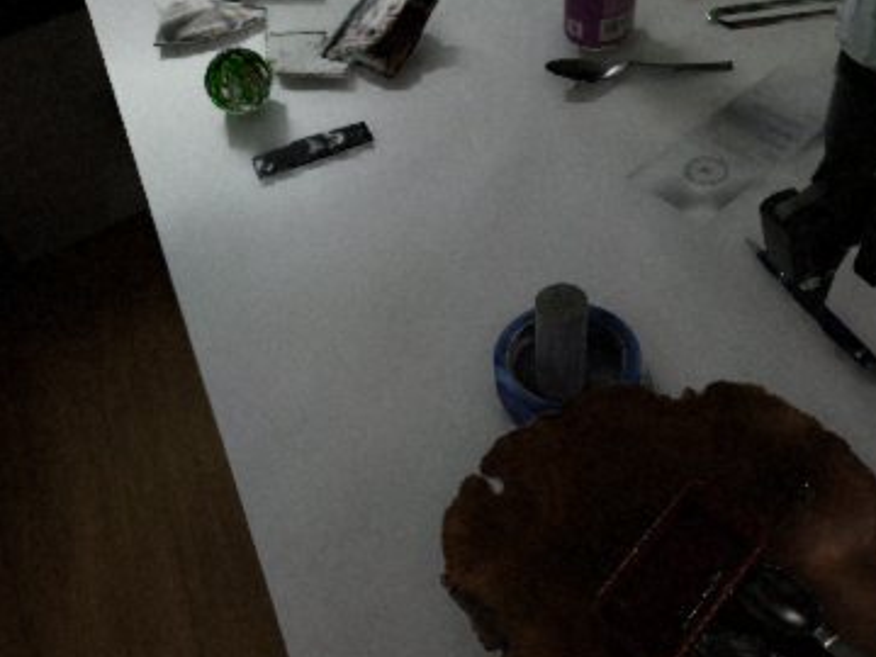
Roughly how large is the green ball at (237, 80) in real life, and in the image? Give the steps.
Physical size ≈ 6.3 cm
Opposite edges: (214, 104), (262, 56)
Size in pixels = √((262 − 214)² + (104 − 56)²) = 68 px
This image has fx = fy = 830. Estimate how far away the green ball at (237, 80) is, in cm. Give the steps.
Depth = focal length × physical size / size in pixels = 830 × 6.3 / 68 = 76.9 cm
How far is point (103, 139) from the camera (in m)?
1.734
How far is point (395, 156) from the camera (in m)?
0.733
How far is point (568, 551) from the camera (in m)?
0.473
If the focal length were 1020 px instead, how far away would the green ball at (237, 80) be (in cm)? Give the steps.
Depth = focal length × physical size / size in pixels = 1020 × 6.3 / 68 = 94.5 cm
